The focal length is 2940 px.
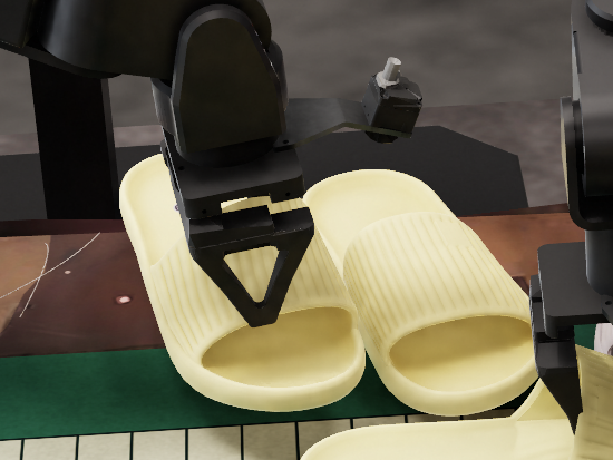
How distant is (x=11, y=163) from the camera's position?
2.512m

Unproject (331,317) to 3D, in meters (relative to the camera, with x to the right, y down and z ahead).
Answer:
(0.014, 0.049, 1.646)

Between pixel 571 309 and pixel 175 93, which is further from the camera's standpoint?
pixel 175 93

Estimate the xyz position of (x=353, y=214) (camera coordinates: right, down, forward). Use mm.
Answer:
(29, -10, 1818)

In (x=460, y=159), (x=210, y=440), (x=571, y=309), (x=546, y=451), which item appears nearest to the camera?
(x=571, y=309)

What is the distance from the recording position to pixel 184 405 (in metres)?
1.672

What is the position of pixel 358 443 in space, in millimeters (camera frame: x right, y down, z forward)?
(27, 111, 1522)

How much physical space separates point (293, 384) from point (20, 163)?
3.137ft

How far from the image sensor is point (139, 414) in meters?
1.667

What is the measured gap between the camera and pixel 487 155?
8.132 ft

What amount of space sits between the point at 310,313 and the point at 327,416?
0.059 metres

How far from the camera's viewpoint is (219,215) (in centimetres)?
155.8

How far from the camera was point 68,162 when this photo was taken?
2141 mm

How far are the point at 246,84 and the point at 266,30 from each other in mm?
30

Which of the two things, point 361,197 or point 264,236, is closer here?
point 264,236

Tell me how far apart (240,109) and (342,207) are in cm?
30.8

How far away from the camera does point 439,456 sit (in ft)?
4.982

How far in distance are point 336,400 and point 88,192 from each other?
23.46 inches

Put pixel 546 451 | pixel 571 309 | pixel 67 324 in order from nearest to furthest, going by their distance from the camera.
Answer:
pixel 571 309
pixel 546 451
pixel 67 324

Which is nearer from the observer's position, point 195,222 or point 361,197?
point 195,222

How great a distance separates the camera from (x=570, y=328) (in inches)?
56.95

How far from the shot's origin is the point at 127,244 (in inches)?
72.07

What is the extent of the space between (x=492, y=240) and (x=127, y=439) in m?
0.293
